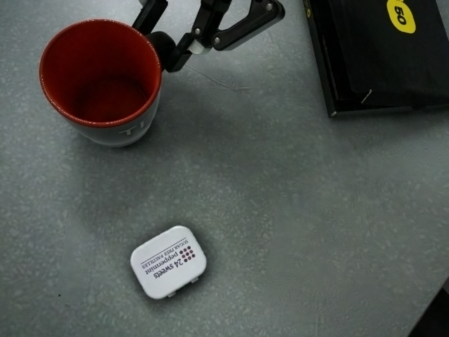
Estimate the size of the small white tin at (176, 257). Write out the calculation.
Physical size ≈ 5.9 cm
Endpoints: (139, 281), (199, 244)
Apparent size = √((199 − 139)² + (281 − 244)²) = 70 px
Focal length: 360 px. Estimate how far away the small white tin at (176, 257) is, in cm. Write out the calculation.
Distance from the camera = focal length × physical size / apparent size = 360 × 5.9 / 70 = 30.3 cm
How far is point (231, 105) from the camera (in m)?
0.38
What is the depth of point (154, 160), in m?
0.35
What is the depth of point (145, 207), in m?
0.34
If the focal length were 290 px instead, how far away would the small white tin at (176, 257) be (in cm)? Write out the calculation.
Distance from the camera = focal length × physical size / apparent size = 290 × 5.9 / 70 = 24.4 cm
